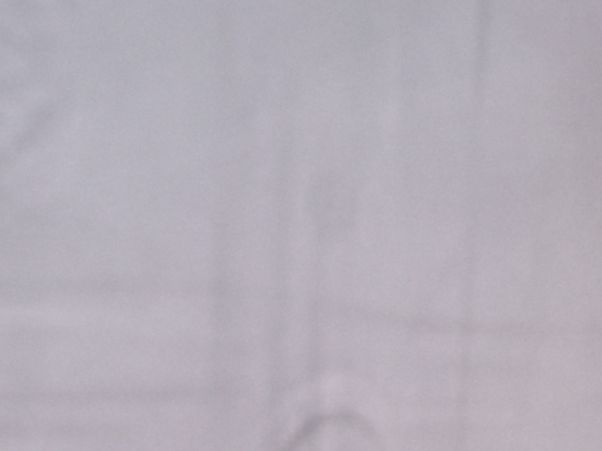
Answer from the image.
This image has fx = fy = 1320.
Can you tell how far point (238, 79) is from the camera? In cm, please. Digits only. 19.6
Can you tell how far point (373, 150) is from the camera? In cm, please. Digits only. 21.2
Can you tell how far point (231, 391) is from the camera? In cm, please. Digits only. 19.6
